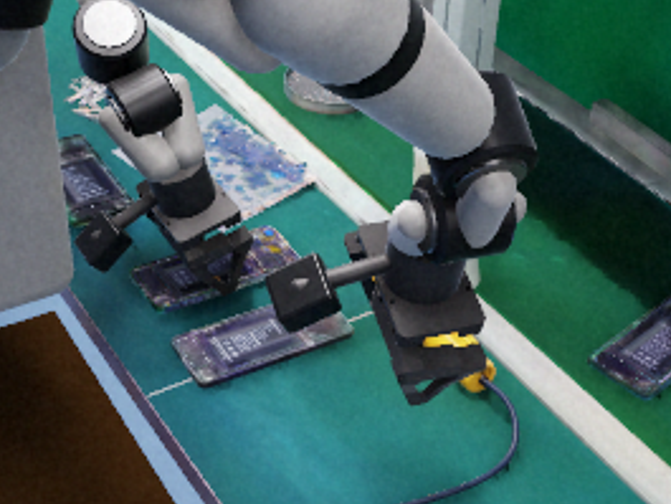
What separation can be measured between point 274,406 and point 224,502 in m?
0.118

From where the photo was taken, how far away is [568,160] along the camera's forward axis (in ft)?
4.674

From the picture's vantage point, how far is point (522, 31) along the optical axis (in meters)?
1.573

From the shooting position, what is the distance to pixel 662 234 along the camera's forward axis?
1.316 m

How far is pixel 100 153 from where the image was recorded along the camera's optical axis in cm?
141.1

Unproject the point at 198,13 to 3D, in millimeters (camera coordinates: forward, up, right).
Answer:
(532, 102, -58)

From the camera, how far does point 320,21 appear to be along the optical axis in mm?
523

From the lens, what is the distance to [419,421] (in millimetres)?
1088

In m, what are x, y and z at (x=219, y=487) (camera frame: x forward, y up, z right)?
(1.021, -0.195, -0.096)

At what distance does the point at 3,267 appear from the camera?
3.180ft

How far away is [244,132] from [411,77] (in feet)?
2.804

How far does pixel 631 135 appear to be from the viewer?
142.2cm

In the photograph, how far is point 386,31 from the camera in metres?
0.557

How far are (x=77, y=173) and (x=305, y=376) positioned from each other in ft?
1.303

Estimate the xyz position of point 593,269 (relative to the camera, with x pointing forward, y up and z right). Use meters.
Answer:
(1.262, -0.018, 0.267)
